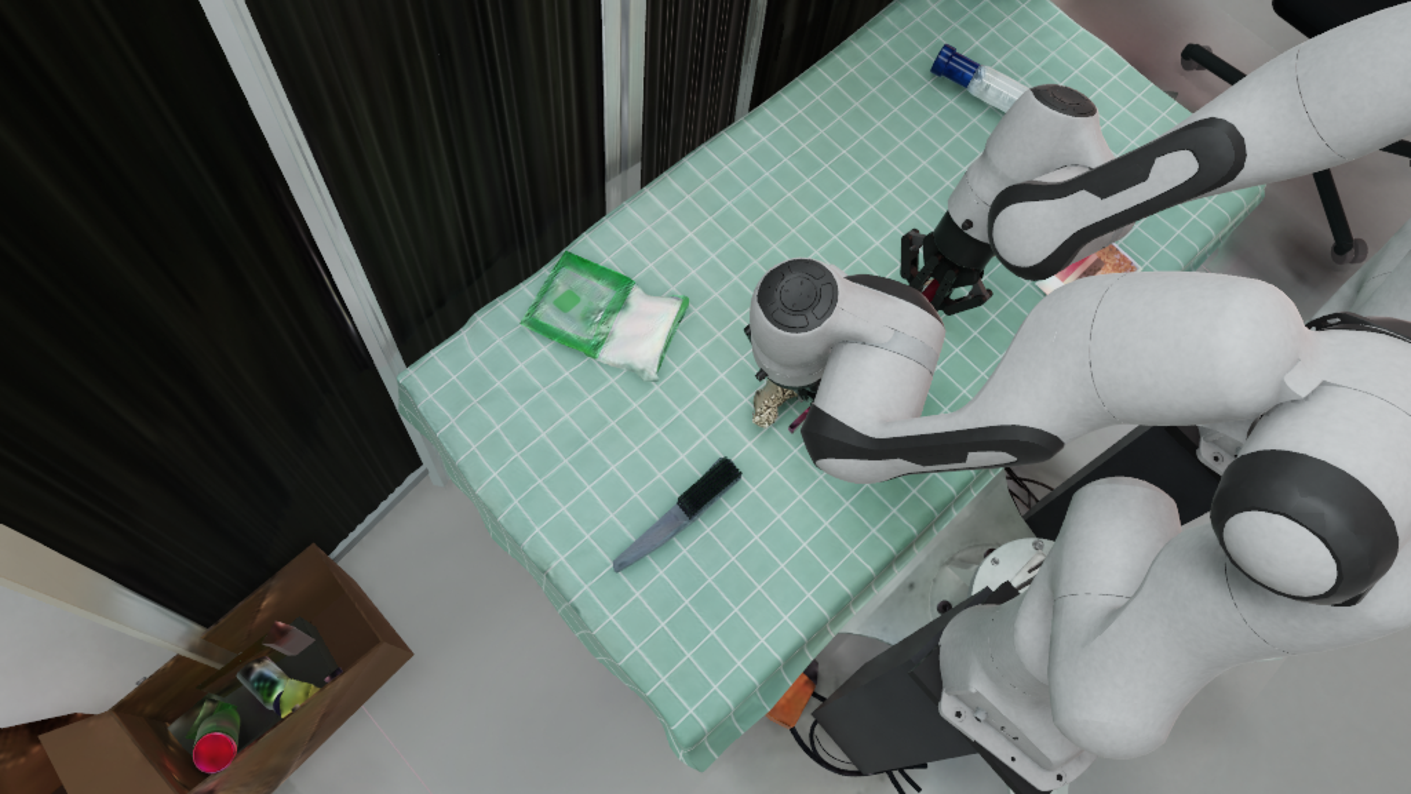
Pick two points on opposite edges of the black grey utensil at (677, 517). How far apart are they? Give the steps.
Real size ≈ 19.8 cm
Opposite edges: (618, 573), (734, 464)
Size in pixels = √((734 − 618)² + (573 − 464)²) = 159 px
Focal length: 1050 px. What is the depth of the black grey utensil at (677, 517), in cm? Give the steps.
Depth = focal length × real size / size in pixels = 1050 × 19.8 / 159 = 130.8 cm
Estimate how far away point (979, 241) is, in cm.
120.3
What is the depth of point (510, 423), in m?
1.354
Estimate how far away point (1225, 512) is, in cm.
65.6
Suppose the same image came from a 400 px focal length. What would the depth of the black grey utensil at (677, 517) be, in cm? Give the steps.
Depth = focal length × real size / size in pixels = 400 × 19.8 / 159 = 49.8 cm
